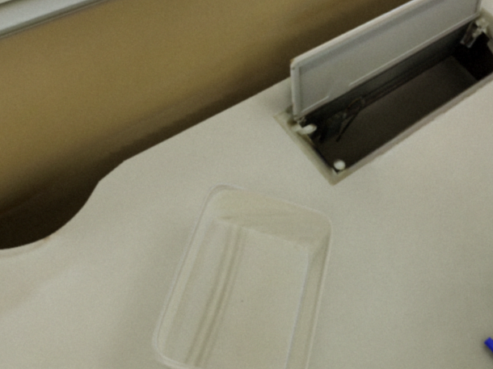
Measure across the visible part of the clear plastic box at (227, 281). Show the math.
Physical span ≈ 15.7 cm
Edges: (175, 271), (320, 300)
Span in the image = √((320 − 175)² + (300 − 271)²) = 148 px
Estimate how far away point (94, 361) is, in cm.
58.2
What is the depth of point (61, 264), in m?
0.635
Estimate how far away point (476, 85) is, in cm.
91.0
